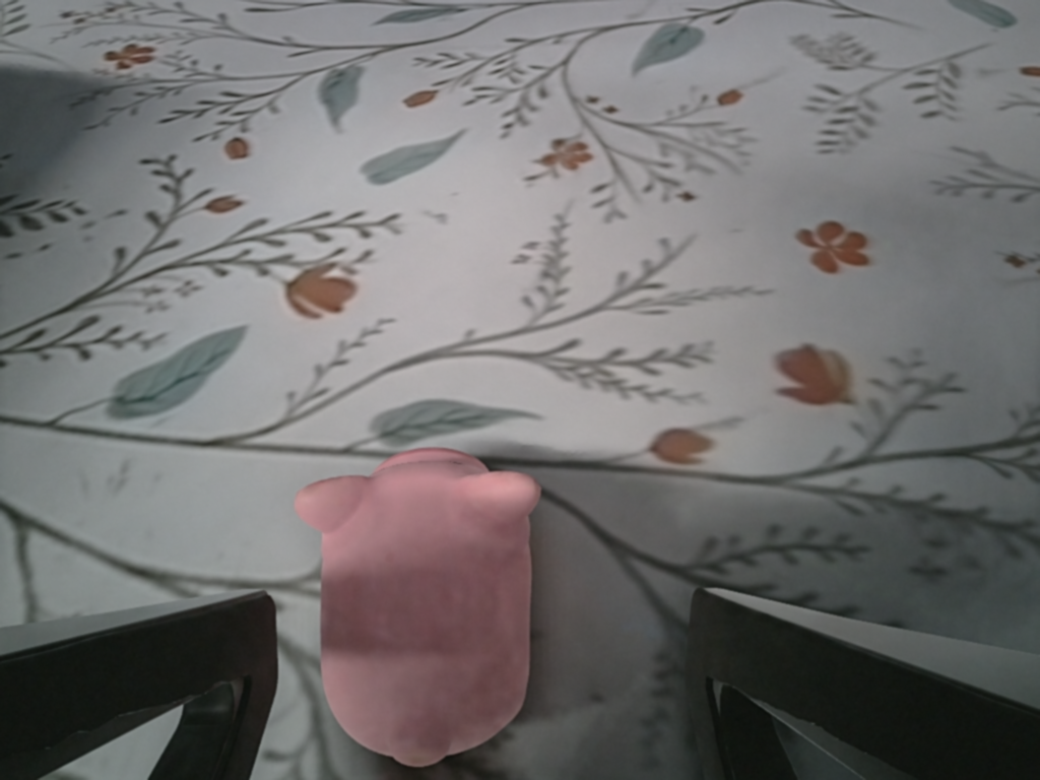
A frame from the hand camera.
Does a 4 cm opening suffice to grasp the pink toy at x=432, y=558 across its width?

Yep

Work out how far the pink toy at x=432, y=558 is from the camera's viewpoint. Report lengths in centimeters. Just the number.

10.2

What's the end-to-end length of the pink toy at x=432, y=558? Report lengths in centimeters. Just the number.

4.5

